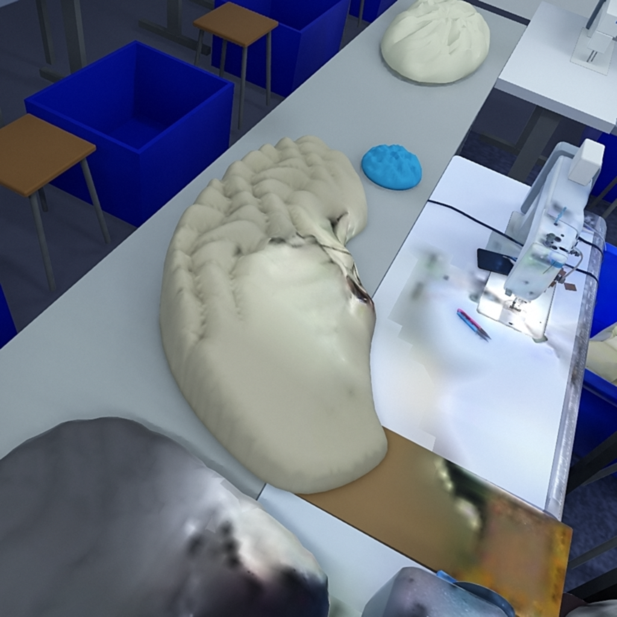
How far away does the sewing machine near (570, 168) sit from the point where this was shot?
Approx. 1.49 metres.

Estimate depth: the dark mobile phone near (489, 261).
Approx. 1.54 metres.

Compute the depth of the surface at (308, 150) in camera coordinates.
Approx. 1.54 metres.

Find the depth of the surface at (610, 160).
Approx. 3.10 metres.

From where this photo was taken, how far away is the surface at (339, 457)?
Approx. 1.04 metres.

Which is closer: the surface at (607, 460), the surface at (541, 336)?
The surface at (541, 336).

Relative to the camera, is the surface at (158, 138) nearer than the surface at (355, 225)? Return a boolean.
False

